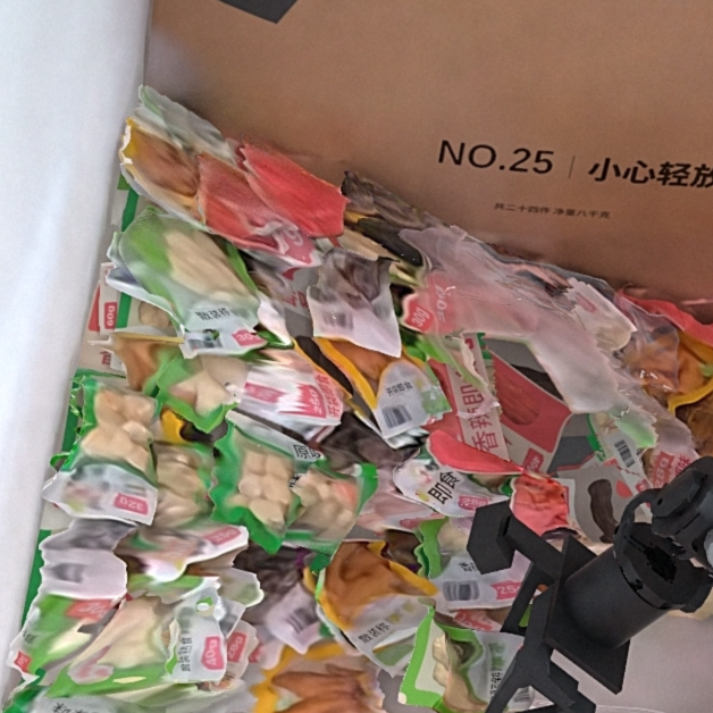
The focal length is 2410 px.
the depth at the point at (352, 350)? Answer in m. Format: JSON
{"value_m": 1.86}

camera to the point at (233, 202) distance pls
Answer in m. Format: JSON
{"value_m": 1.90}

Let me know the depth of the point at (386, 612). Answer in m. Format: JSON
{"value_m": 1.80}

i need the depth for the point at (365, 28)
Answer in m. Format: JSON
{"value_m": 1.90}

